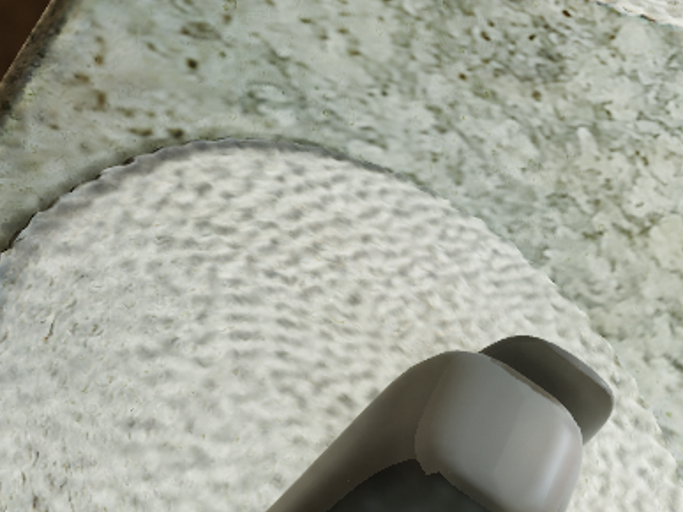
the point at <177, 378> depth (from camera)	2.1 m.
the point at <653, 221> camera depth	2.3 m.
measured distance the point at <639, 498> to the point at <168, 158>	0.3 m.
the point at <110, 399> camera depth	2.0 m.
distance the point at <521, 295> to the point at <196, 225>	0.2 m.
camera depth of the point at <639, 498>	2.2 m.
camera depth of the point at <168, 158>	2.1 m.
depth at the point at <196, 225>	2.1 m.
